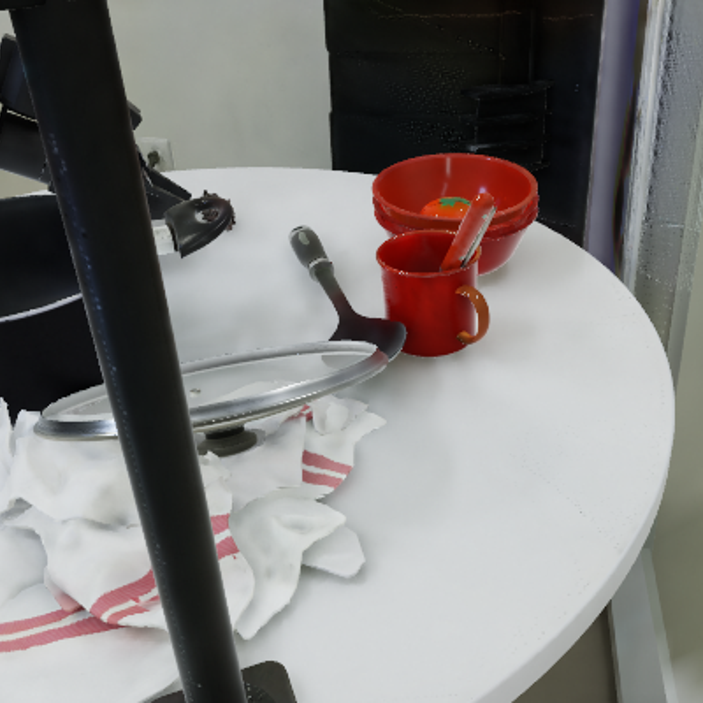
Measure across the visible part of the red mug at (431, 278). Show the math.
Physical size ≈ 11.5 cm
Edges: (425, 230), (442, 355)
Size in the image = sqrt((442 - 425)^2 + (355 - 230)^2) = 126 px
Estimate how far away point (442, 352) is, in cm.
75.3
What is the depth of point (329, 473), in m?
0.622
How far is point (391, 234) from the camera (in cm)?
85.9
